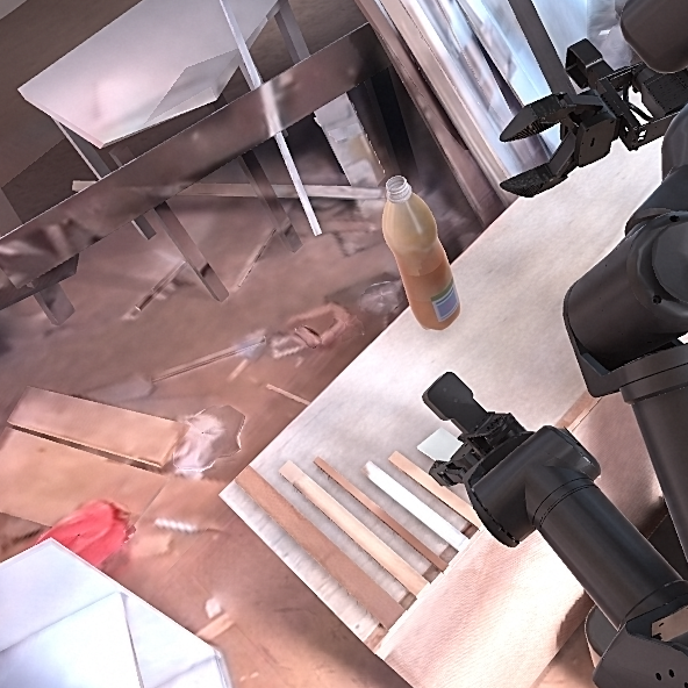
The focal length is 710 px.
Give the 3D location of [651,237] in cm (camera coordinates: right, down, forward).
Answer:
(22.2, -7.6, 51.6)

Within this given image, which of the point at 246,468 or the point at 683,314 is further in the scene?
the point at 246,468

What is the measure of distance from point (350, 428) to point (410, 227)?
35.1 centimetres

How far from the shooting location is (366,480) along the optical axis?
3.674 feet

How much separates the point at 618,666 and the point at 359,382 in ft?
2.396

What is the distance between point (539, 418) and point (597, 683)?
0.529 m

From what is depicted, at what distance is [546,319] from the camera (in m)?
1.196

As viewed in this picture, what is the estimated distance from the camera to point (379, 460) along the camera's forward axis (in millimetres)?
1134

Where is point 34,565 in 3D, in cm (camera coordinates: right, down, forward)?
(-63.3, 45.5, 145.1)

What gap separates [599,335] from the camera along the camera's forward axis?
1.922 ft

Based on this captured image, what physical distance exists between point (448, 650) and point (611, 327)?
0.782m

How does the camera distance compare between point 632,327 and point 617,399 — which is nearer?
point 632,327

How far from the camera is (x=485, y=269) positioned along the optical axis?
1.307 meters

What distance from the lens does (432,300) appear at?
1.164 meters

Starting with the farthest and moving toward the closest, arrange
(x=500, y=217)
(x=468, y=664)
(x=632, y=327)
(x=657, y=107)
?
1. (x=500, y=217)
2. (x=468, y=664)
3. (x=657, y=107)
4. (x=632, y=327)

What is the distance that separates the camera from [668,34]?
584 millimetres

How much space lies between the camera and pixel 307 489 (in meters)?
1.133

